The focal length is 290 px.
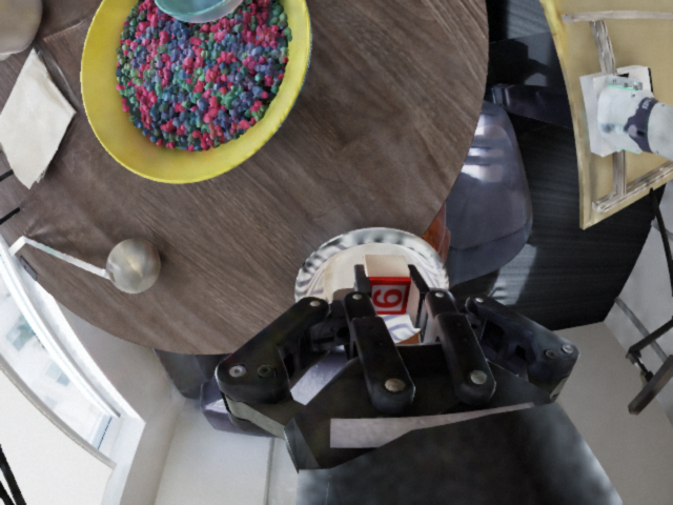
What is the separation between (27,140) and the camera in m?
0.19

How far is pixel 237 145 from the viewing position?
0.18 metres

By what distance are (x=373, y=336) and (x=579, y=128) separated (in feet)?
2.45

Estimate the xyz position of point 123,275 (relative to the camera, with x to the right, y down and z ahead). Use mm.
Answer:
(-221, 23, 246)

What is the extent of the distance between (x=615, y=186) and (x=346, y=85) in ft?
2.64

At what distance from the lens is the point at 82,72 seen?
0.12 metres

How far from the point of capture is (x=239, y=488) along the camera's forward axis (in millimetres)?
1041

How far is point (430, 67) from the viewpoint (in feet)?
0.67

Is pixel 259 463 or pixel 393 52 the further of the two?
pixel 259 463

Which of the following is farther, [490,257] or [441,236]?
[490,257]

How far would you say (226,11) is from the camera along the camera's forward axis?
11.9 cm

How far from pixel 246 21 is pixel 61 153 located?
0.28 meters

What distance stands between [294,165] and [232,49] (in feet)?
0.38

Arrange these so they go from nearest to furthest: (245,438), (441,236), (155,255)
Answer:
(155,255) → (441,236) → (245,438)

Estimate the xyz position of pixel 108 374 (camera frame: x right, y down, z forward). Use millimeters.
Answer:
(-895, 478, 829)

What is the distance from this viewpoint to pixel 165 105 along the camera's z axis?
0.555 ft

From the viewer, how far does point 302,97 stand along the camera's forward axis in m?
0.22
